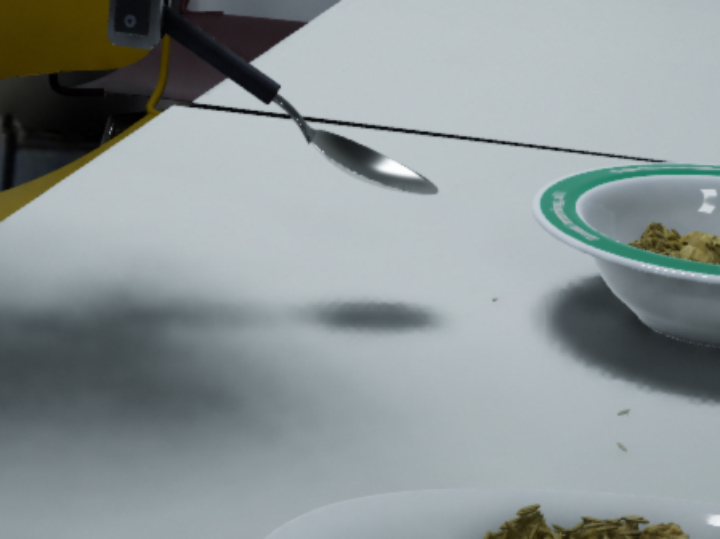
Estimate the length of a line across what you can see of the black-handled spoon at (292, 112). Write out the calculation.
Actual span ≈ 12.9 cm
Opposite edges: (162, 26), (413, 193)
Span in pixels = √((413 − 162)² + (193 − 26)²) = 301 px
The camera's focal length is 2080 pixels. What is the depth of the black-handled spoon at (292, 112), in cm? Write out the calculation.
Distance from the camera = focal length × actual span / span in pixels = 2080 × 12.9 / 301 = 89.1 cm
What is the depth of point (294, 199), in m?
1.051
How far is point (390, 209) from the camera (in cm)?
104.4
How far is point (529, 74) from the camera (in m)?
1.332
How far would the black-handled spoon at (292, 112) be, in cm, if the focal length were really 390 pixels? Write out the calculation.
Distance from the camera = focal length × actual span / span in pixels = 390 × 12.9 / 301 = 16.7 cm
